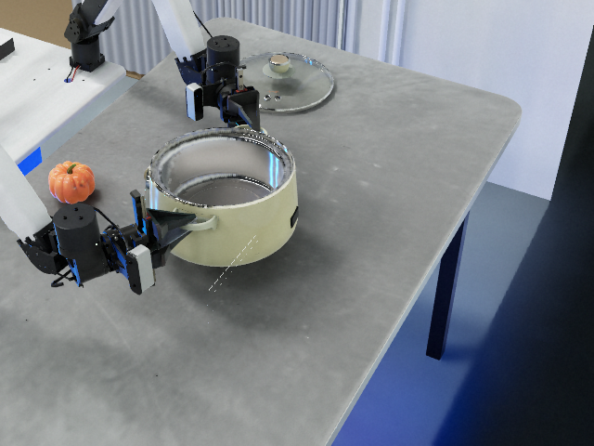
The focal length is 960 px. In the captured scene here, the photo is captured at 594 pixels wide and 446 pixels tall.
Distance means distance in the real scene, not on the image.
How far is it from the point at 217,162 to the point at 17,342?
18.03 inches

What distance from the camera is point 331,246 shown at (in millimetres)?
1678

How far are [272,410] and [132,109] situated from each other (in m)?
0.841

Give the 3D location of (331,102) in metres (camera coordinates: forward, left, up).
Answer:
(2.032, -0.073, 0.254)

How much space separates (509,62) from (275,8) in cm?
76.1

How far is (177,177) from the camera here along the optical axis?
165.2 cm

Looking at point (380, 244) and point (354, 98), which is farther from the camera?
point (354, 98)

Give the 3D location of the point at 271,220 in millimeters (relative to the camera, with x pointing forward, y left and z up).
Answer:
(1529, 41, 4)

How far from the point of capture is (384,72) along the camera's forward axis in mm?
2133

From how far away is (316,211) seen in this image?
175.2 centimetres

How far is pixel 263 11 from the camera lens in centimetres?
308.1

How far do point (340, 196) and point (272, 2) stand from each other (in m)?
1.421

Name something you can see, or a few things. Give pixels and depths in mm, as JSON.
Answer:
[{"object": "orange pumpkin", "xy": [75, 186], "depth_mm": 1722}, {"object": "pale green pot", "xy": [230, 197], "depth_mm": 1647}]

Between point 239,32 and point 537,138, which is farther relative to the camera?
point 537,138

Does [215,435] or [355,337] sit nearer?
[215,435]

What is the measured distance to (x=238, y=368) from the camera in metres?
1.458

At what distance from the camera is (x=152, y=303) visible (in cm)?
156.1

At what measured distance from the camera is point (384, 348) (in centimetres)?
150.8
